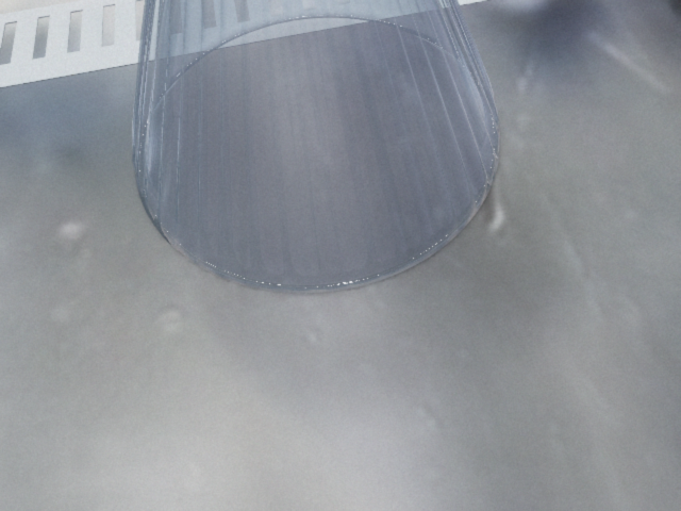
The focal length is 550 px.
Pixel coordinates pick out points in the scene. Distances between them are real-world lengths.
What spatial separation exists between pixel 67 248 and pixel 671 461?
0.162 meters

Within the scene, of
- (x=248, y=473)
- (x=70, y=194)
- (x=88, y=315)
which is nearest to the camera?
(x=248, y=473)

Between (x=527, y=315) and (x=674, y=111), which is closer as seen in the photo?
(x=527, y=315)

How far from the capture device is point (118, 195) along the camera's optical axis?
167 mm

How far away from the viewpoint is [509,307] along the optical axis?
0.462 feet

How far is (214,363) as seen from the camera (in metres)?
0.138

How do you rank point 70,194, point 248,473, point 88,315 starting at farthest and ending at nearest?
point 70,194 → point 88,315 → point 248,473

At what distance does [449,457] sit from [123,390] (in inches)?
3.13

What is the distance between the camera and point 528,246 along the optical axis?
0.149m

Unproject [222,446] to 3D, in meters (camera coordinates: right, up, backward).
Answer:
(-0.027, -0.044, -0.128)

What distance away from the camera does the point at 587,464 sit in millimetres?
121

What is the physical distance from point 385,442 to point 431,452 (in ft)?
0.034

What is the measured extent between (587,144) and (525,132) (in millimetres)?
18

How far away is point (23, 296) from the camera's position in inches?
5.95

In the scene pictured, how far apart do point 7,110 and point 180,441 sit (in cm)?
13.3

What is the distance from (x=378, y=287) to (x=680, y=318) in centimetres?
7.5

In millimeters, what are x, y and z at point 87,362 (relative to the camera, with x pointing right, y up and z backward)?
(-64, -27, -140)

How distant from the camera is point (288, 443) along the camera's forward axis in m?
0.127

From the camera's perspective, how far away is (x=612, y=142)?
0.165 meters

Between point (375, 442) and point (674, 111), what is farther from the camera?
point (674, 111)

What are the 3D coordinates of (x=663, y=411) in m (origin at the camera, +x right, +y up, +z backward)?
(0.073, -0.035, -0.126)

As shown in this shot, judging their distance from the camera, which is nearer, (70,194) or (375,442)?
(375,442)

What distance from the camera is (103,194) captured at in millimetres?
167
